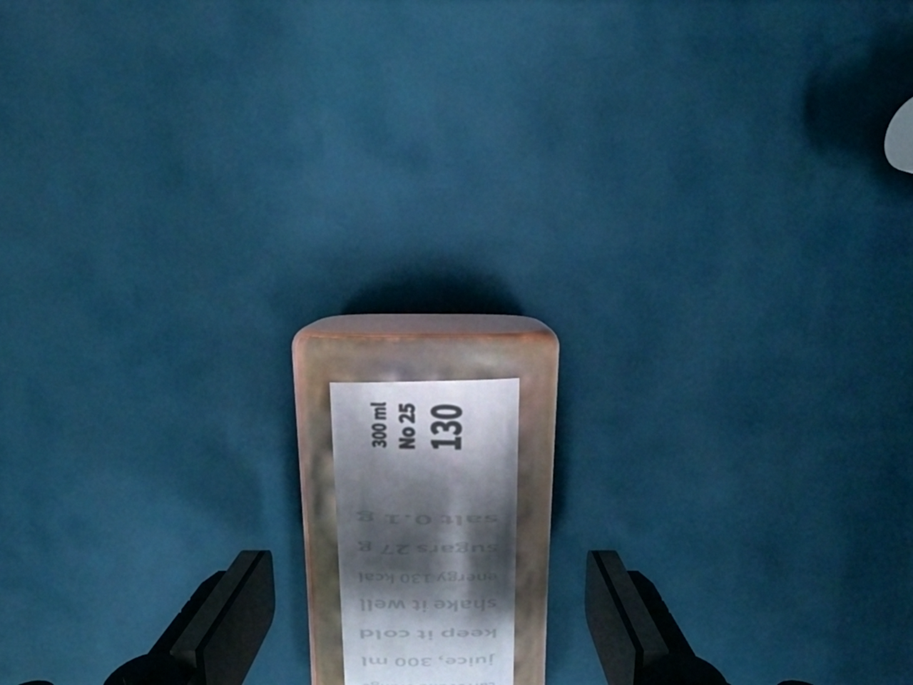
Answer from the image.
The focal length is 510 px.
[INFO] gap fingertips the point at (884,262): 16 centimetres
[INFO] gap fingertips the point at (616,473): 6 centimetres
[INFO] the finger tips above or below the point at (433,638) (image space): above
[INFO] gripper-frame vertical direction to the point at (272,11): up
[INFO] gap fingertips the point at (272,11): 16 centimetres
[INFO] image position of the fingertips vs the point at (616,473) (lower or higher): lower
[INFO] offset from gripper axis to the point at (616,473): right: 6 centimetres and up: 2 centimetres
